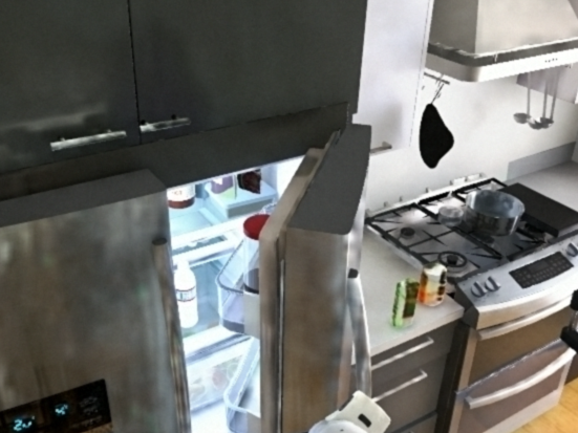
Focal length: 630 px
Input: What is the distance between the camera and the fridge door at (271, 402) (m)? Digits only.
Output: 1.18
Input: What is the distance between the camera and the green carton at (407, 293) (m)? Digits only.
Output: 2.03
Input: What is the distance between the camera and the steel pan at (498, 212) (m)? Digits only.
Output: 2.65
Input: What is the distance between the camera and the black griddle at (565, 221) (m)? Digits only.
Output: 2.54
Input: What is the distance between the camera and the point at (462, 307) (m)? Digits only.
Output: 2.22
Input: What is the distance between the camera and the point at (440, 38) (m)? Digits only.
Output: 2.17
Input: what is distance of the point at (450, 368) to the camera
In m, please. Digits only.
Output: 2.35
